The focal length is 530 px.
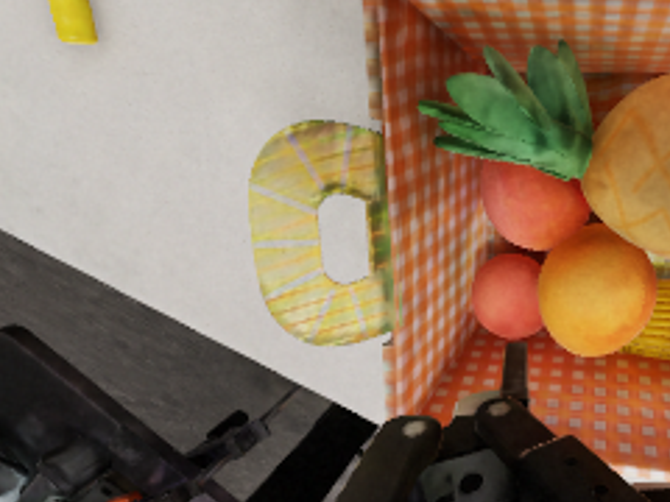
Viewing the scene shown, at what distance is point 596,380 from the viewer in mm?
219

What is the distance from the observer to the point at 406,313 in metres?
0.213

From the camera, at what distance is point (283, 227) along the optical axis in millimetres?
203

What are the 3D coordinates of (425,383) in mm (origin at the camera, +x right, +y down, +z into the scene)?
(45, 60, 234)

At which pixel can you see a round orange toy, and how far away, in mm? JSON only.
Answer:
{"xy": [590, 263], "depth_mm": 194}

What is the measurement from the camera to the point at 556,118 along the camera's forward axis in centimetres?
19.5

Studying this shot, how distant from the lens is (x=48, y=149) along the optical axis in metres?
0.395

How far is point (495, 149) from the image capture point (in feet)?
0.654

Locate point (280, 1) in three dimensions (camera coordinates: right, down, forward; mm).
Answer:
(-15, -125, 305)

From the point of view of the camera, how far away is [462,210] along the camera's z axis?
245 millimetres

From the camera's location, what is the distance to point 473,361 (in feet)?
0.834
